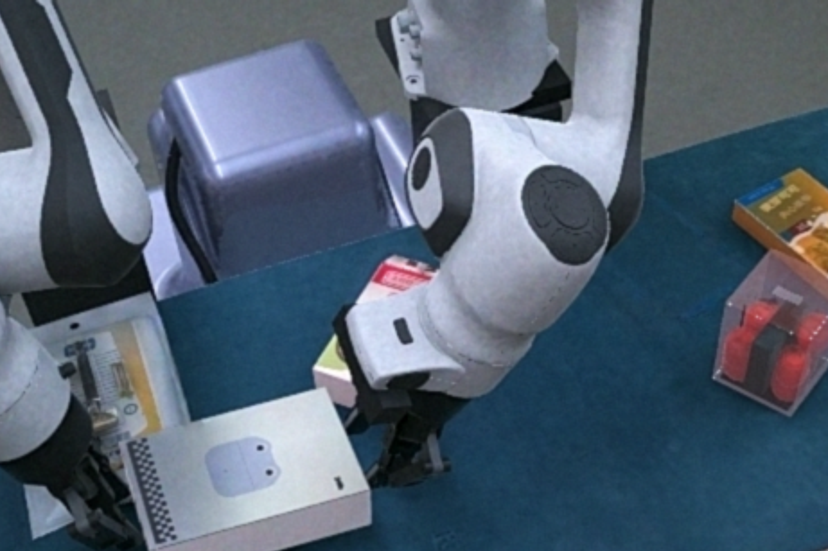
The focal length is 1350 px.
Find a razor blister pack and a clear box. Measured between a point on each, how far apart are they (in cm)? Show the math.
Razor blister pack: at (76, 345), depth ≈ 131.3 cm
Clear box: at (780, 365), depth ≈ 119.1 cm
Gap in the image plane ≈ 65.3 cm
Depth gap = 131.3 − 119.1 = 12.2 cm
Total distance = √(gap in the image plane² + depth gap²) = √(65.3² + 12.2²) = 66.4 cm
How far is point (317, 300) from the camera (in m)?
1.362
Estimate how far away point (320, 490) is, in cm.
109.1
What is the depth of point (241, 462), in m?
1.111
